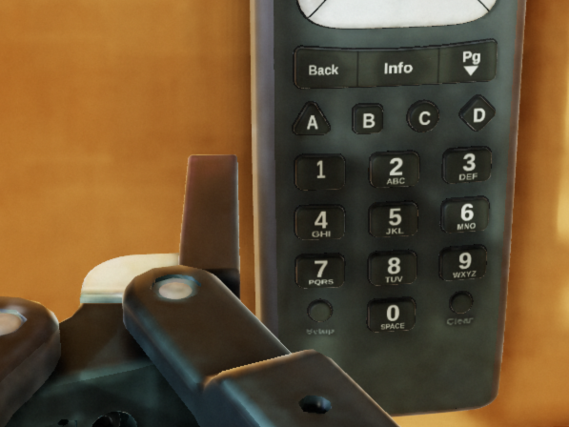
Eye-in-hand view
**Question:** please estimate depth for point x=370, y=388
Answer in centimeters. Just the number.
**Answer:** 21.4

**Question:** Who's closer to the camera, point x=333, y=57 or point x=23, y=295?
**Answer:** point x=333, y=57

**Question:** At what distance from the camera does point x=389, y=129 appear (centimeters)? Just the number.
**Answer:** 19.6

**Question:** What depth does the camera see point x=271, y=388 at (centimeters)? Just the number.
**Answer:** 9.9

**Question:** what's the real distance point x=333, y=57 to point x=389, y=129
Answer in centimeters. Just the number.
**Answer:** 1.7

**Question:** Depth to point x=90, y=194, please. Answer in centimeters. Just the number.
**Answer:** 21.9

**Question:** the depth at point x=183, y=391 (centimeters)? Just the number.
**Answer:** 11.0

